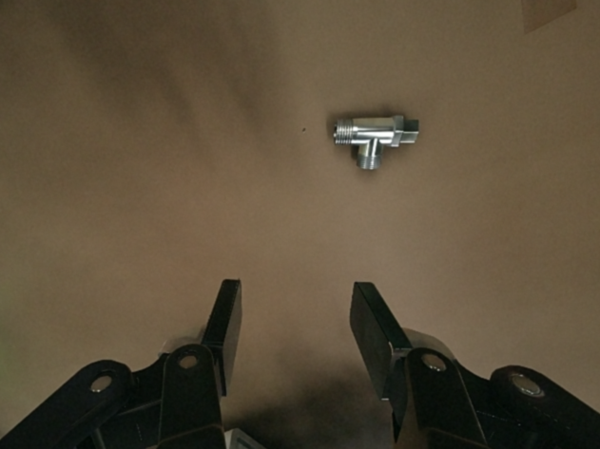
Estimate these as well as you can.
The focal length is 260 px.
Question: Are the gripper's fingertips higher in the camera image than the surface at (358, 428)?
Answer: Yes.

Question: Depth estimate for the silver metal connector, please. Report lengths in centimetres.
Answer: It's about 19.2 centimetres away.

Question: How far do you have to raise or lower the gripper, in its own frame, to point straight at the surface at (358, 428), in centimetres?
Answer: It's 35.1 centimetres down.

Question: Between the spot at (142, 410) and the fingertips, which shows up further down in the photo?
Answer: In the photo, the spot at (142, 410) appears further down.

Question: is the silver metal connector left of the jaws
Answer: No.

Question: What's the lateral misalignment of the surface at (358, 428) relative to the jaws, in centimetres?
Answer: Approximately 11.7 centimetres right.

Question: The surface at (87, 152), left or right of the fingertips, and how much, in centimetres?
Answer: I'd say 17.5 centimetres left.

